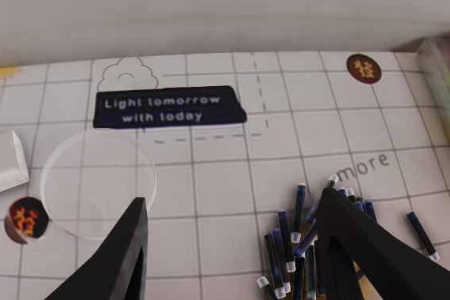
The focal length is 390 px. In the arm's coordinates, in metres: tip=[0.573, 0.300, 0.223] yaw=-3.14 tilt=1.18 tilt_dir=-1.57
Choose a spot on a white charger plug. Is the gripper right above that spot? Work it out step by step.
White charger plug: pixel (7, 158)
Going straight down, the gripper lands at: (208, 291)
Error right in the picture: about -0.168 m
Error up in the picture: about 0.096 m
Picture right, in the arm's axes = (cos(yaw), sin(yaw)) = (cos(-3.14), sin(-3.14)) = (-1.000, -0.002)
Picture up, in the arm's axes = (-sin(yaw), cos(yaw)) = (0.002, -1.000)
Move = error right * picture right + error up * picture up = -0.168 * (-1.000, -0.002) + 0.096 * (0.002, -1.000) = (0.168, -0.096) m
Target = tip + move = (0.573, 0.300) + (0.168, -0.096) = (0.741, 0.204) m
Length of the move = sqrt(0.168^2 + (-0.096)^2) = 0.193 m
Lined up (within 0.02 m)? 0.193 >= 0.02, so no
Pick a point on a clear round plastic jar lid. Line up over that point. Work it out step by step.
Clear round plastic jar lid: pixel (88, 181)
Going straight down, the gripper lands at: (208, 291)
Error right in the picture: about -0.101 m
Error up in the picture: about 0.090 m
Picture right, in the arm's axes = (cos(yaw), sin(yaw)) = (cos(-3.14), sin(-3.14)) = (-1.000, -0.002)
Picture up, in the arm's axes = (-sin(yaw), cos(yaw)) = (0.002, -1.000)
Move = error right * picture right + error up * picture up = -0.101 * (-1.000, -0.002) + 0.090 * (0.002, -1.000) = (0.101, -0.090) m
Target = tip + move = (0.573, 0.300) + (0.101, -0.090) = (0.674, 0.210) m
Length of the move = sqrt(0.101^2 + (-0.090)^2) = 0.135 m
Lined up already (within 0.02 m)? 0.135 >= 0.02, so no
